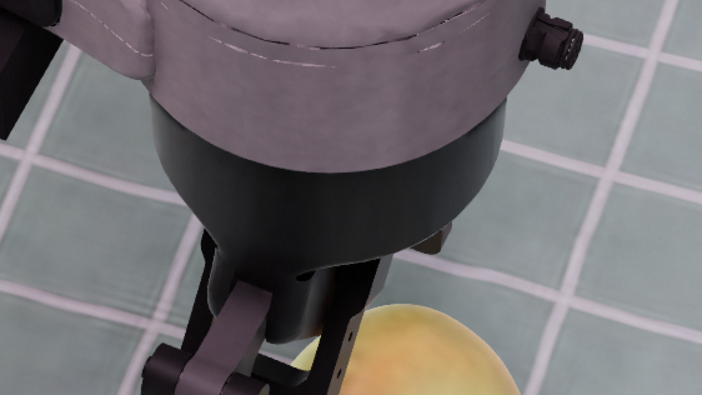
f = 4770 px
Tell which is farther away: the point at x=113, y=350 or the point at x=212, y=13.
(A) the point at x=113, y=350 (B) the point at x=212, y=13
(A)
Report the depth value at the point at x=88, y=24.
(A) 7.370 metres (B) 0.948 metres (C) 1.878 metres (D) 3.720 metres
(B)
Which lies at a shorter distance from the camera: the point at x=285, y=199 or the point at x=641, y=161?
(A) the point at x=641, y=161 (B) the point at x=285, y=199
(B)
